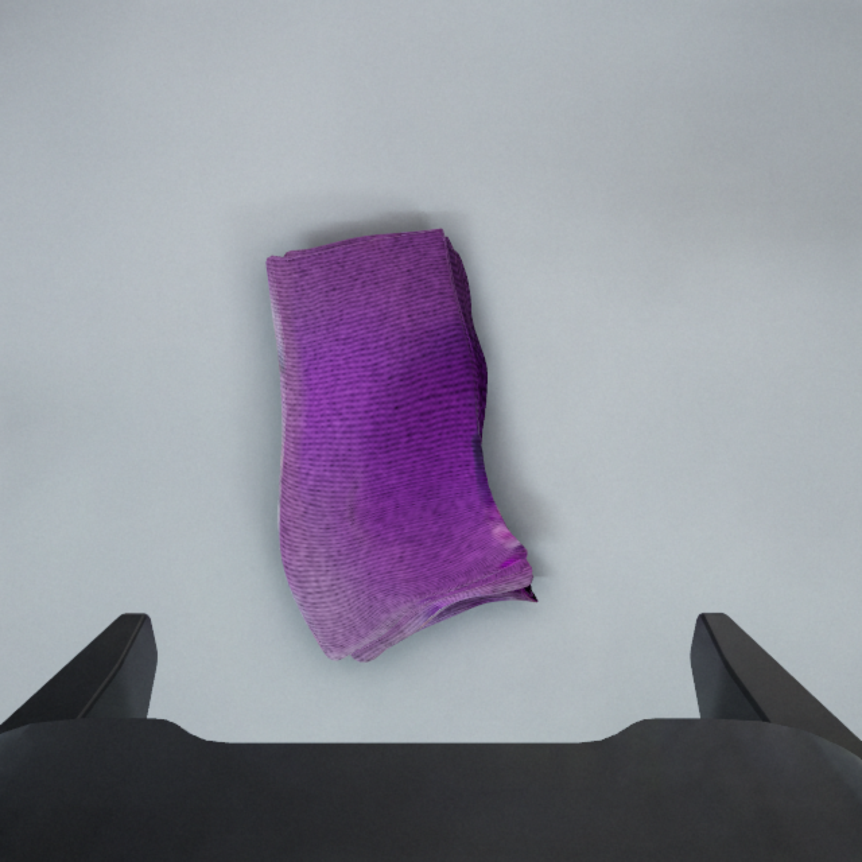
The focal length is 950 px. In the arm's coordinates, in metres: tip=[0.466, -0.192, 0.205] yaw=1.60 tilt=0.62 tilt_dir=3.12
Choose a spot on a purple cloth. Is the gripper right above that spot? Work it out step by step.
Purple cloth: pixel (406, 539)
Spot straight below the gripper: (411, 558)
Gap right in the picture: about -0.002 m
Gap up in the picture: about 0.007 m
Picture right, in the arm's axes = (cos(yaw), sin(yaw)) = (cos(1.60), sin(1.60)) = (-0.029, 1.000)
Picture up, in the arm's axes = (-sin(yaw), cos(yaw)) = (-1.000, -0.029)
Move = gap right * picture right + gap up * picture up = -0.002 * (-0.029, 1.000) + 0.007 * (-1.000, -0.029) = (-0.007, -0.002) m
New position = tip + move = (0.466, -0.192) + (-0.007, -0.002) = (0.459, -0.194) m
Distance to move = sqrt((-0.007)^2 + (-0.002)^2) = 0.007 m
Lined up (within 0.02 m)? 0.007 < 0.02, so yes
